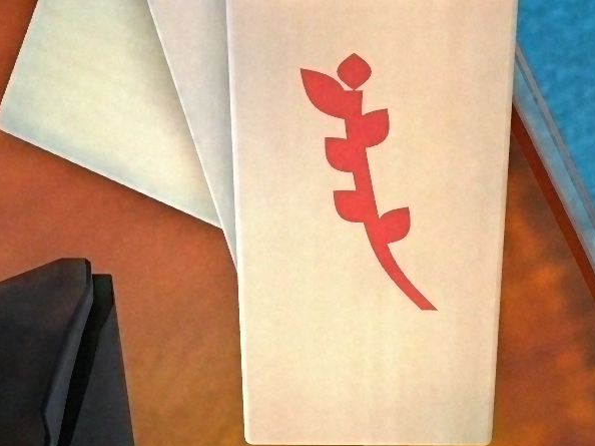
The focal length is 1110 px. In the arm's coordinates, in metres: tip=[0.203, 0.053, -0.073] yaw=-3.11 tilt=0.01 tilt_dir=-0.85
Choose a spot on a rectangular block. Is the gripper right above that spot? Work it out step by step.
Rectangular block: pixel (368, 89)
Going straight down, the gripper lands at: (390, 325)
Gap right in the picture ~ -0.003 m
Gap up in the picture ~ 0.027 m
Picture right, in the arm's axes = (cos(yaw), sin(yaw)) = (cos(-3.11), sin(-3.11)) = (-1.000, -0.032)
Picture up, in the arm's axes = (-sin(yaw), cos(yaw)) = (0.032, -1.000)
Move = gap right * picture right + gap up * picture up = -0.003 * (-1.000, -0.032) + 0.027 * (0.032, -1.000) = (0.004, -0.027) m
Target = tip + move = (0.203, 0.053) + (0.004, -0.027) = (0.207, 0.026) m
Length of the move = sqrt(0.004**2 + (-0.027)**2) = 0.027 m
Lined up (within 0.02 m)? 0.027 >= 0.02, so no
